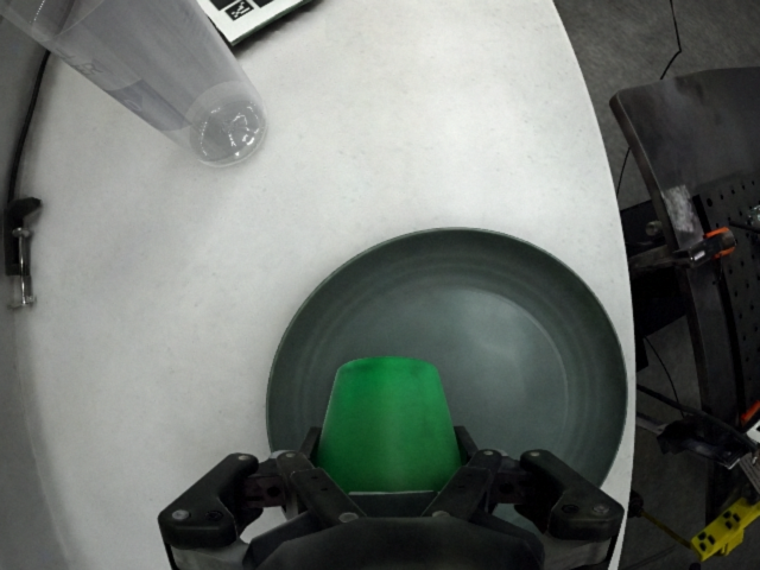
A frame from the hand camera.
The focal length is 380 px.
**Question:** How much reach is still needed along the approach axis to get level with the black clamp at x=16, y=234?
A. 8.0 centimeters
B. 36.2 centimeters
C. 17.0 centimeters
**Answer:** A

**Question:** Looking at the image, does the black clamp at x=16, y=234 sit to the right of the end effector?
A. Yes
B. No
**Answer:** B

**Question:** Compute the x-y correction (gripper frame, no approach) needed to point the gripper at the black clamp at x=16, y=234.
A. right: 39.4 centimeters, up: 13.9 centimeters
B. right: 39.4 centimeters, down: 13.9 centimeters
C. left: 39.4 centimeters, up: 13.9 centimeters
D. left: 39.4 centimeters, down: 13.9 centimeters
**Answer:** C

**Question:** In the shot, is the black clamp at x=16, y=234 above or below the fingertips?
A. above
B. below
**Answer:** A

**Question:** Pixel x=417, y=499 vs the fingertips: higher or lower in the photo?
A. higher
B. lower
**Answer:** B

